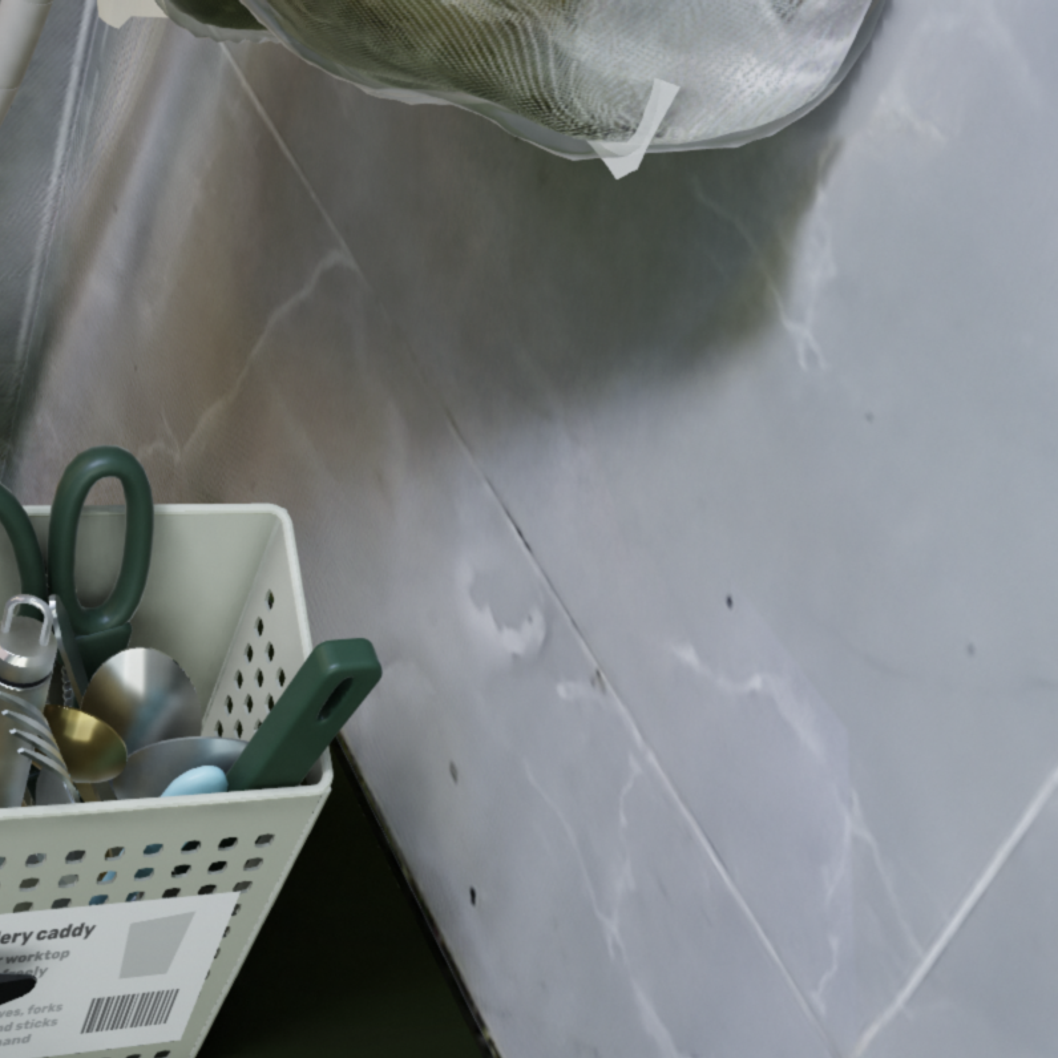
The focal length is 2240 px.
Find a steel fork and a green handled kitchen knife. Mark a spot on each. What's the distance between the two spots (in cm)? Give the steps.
Steel fork: pixel (57, 791), depth ≈ 59.0 cm
Green handled kitchen knife: pixel (291, 727), depth ≈ 57.3 cm
Gap in the image plane ≈ 6.5 cm
Depth gap = 59.0 − 57.3 = 1.7 cm
Distance = √(gap in the image plane² + depth gap²) = √(6.5² + 1.7²) = 6.7 cm
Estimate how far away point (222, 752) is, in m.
0.600
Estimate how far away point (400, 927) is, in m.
0.752
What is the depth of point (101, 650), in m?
0.608
